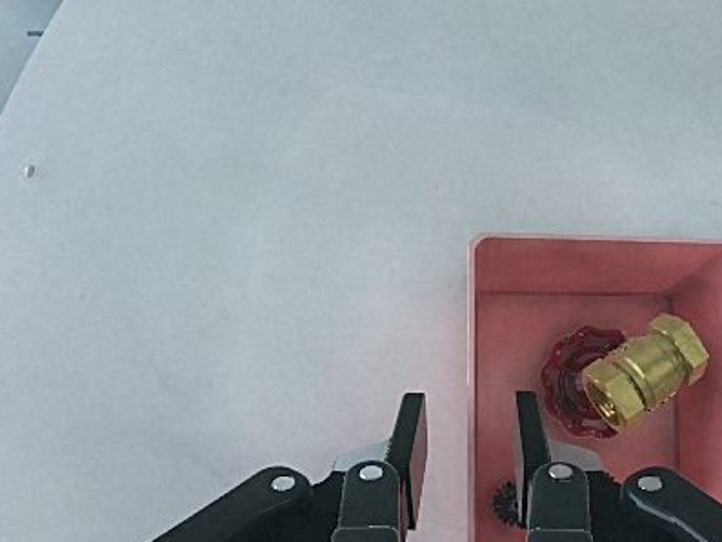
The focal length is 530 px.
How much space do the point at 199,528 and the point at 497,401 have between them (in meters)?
0.151

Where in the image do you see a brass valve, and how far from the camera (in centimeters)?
(673, 344), 14.5 centimeters

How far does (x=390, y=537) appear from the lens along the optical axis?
3.37 inches

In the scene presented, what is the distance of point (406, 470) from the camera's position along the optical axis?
0.383 ft

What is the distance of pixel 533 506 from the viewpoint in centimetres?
9.4

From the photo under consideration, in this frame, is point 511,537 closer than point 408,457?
No

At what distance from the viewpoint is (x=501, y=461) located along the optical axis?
209 millimetres

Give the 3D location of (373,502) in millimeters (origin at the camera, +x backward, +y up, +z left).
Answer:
(-101, -46, -1)

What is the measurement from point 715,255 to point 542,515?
0.135 metres

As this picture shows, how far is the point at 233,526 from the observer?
9.5 cm

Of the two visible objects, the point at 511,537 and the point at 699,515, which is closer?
the point at 699,515

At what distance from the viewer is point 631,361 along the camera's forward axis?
0.147 m

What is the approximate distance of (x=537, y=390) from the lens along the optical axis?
214 millimetres

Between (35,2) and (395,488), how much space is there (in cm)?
192.2

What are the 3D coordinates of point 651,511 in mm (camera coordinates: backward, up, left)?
(-85, -48, -54)

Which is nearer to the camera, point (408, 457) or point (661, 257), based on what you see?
point (408, 457)

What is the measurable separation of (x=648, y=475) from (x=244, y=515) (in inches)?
3.26

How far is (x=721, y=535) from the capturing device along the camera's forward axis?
0.236ft
